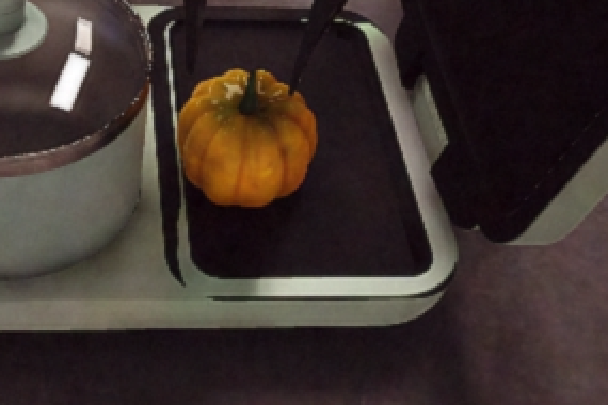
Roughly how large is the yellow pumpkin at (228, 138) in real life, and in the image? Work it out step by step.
Physical size ≈ 8.2 cm
Opposite edges: (177, 138), (317, 138)
Apparent size = 317 - 177 = 140 px
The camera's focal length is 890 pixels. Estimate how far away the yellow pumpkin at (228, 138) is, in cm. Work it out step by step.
Distance from the camera = focal length * physical size / apparent size = 890 * 8.2 / 140 = 52.1 cm
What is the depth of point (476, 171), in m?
0.500
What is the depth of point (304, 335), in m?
0.543
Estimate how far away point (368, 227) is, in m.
0.537
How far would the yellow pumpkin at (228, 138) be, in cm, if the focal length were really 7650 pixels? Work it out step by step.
Distance from the camera = focal length * physical size / apparent size = 7650 * 8.2 / 140 = 448.1 cm
